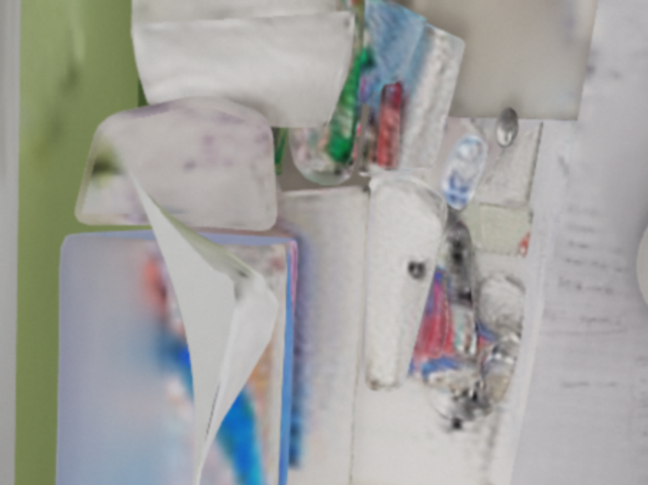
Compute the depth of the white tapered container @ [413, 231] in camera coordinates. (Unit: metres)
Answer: 0.345
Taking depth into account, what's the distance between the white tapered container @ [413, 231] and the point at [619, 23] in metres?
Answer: 0.151
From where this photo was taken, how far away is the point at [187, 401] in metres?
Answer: 0.254
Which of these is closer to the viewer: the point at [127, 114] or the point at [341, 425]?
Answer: point at [127, 114]
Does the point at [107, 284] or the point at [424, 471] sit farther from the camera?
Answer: point at [424, 471]
